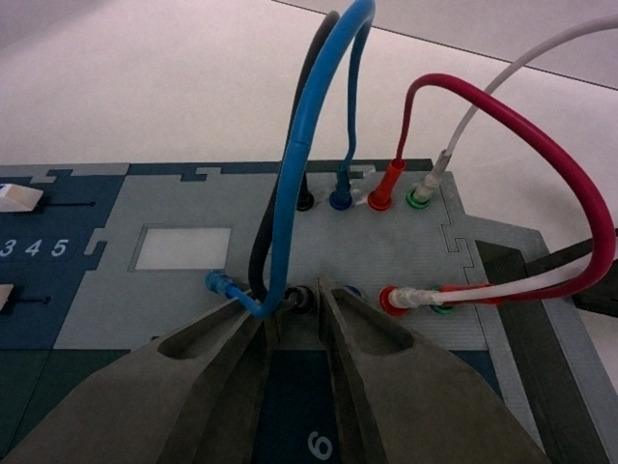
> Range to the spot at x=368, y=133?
26.4 cm
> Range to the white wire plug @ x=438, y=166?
10.0 cm
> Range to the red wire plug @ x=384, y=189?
11.1 cm
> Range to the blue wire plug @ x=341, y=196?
11.4 cm
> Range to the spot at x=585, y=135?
25.3 cm
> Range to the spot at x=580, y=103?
27.4 cm
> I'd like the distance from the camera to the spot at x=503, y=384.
8.9 cm
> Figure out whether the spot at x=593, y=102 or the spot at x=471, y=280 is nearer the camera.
The spot at x=471, y=280
